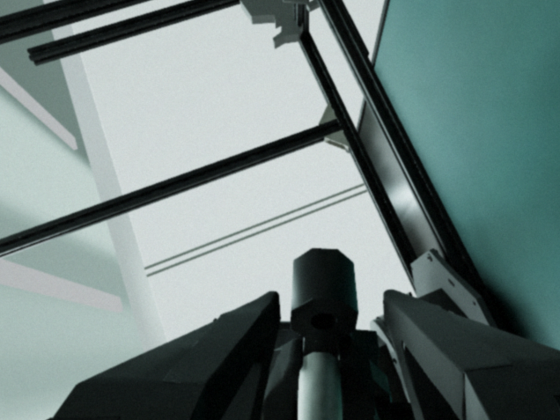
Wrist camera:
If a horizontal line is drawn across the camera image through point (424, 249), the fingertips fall below it.
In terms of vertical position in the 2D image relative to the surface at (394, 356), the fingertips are further up.
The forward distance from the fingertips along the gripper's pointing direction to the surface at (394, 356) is 21.8 cm.
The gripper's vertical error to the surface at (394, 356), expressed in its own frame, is 21.4 cm down.
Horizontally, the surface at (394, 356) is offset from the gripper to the right.
